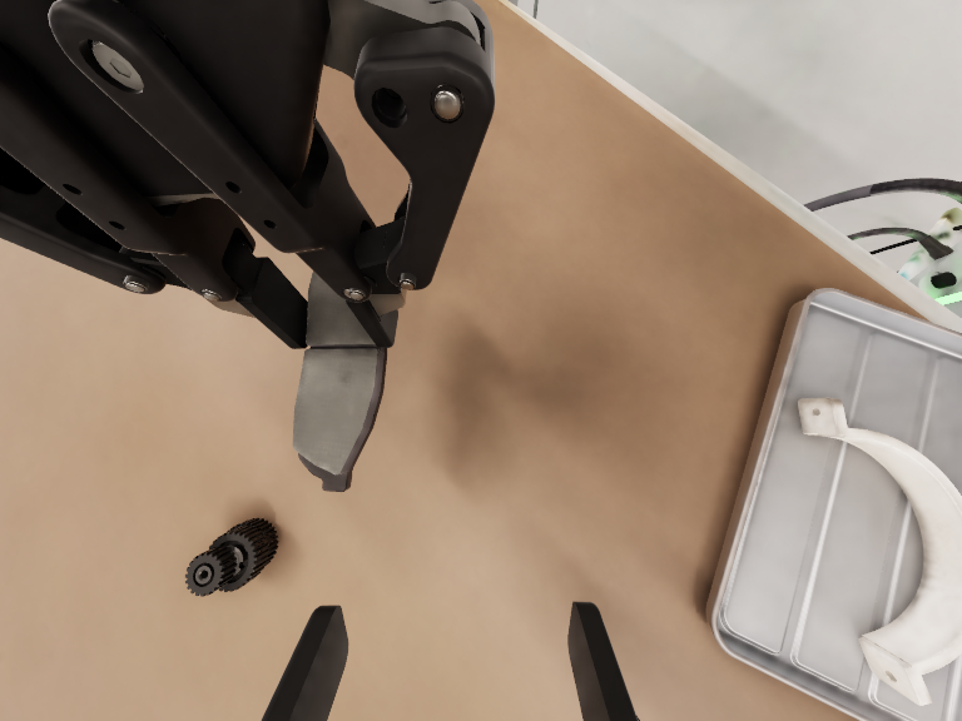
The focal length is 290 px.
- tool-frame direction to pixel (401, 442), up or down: Down.
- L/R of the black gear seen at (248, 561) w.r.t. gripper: Left.
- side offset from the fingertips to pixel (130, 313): Left: 10.6in.
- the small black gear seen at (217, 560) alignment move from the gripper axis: Left: 5.6in / down: 2.3in.
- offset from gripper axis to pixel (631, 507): Right: 4.2in / down: 2.0in.
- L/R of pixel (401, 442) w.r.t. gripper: Left.
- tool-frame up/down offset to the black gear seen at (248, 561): Down: 2.7in.
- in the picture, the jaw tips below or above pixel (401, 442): Below.
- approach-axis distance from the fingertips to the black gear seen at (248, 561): 2.6in.
